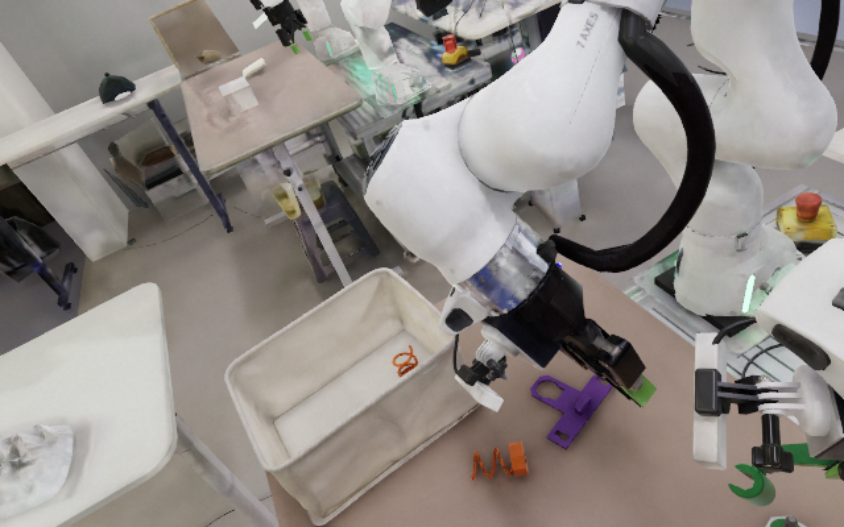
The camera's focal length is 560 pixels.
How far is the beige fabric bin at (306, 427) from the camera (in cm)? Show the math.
Actual size ≈ 25.7 cm
Edge pixels: (296, 319), (405, 460)
Apparent size = sqrt((405 - 296)^2 + (460 - 319)^2) = 178 px
Depth = focal length * actual size / apparent size = 560 * 25.7 / 178 = 80.9 cm
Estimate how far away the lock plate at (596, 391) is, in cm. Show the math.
Actual size ≈ 9.1 cm
Edge pixels: (536, 379), (589, 418)
Apparent size = sqrt((589 - 536)^2 + (418 - 379)^2) = 66 px
Depth = focal length * actual size / apparent size = 560 * 9.1 / 66 = 77.2 cm
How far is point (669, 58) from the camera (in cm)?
39.5
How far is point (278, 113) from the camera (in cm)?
196.0
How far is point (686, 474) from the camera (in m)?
0.638
